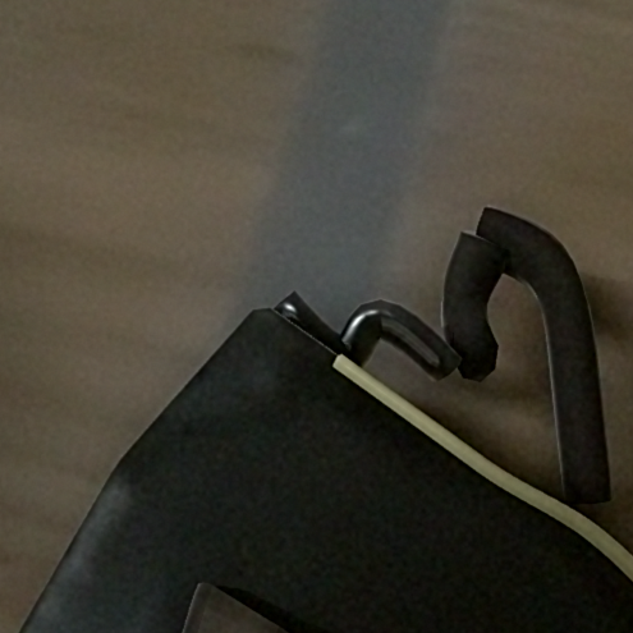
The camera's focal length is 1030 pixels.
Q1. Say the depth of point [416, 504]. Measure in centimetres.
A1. Approx. 9.7 cm

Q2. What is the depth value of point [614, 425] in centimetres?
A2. Approx. 13.0 cm

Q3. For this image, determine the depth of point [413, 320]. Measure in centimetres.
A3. Approx. 10.9 cm

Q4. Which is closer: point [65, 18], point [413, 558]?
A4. Point [413, 558]

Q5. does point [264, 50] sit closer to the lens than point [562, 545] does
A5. No

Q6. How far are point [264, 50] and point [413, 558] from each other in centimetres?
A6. Approx. 8.7 cm

